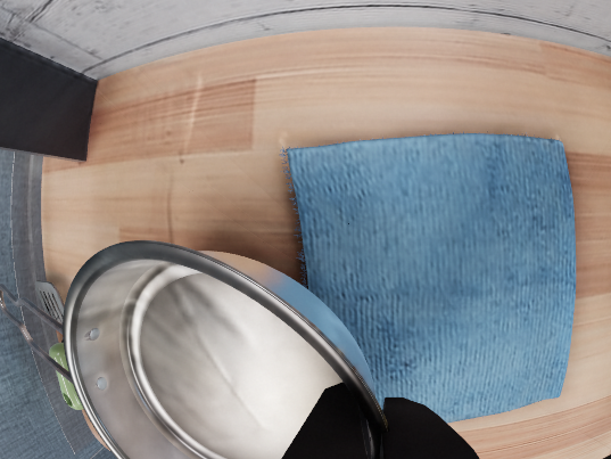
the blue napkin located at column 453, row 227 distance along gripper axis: 29 millimeters
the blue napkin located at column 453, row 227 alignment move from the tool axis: right 28 millimeters / up 50 millimeters
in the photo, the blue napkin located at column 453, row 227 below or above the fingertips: above
